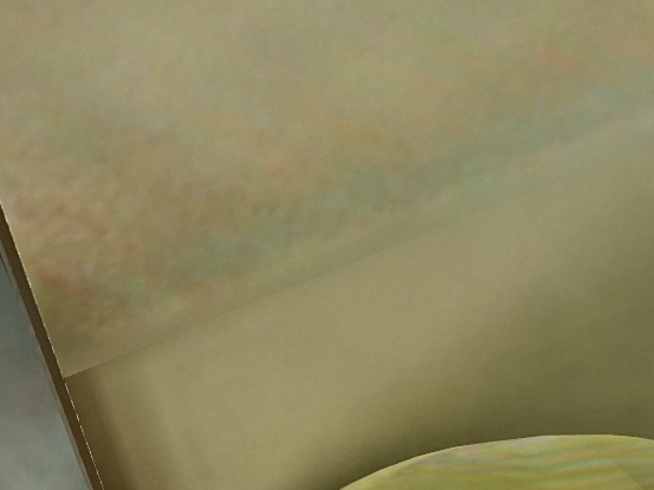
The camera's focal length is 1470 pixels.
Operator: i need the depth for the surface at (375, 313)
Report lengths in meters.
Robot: 0.253 m.
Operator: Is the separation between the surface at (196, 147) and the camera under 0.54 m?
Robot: Yep.
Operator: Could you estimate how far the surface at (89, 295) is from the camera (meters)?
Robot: 0.229 m.
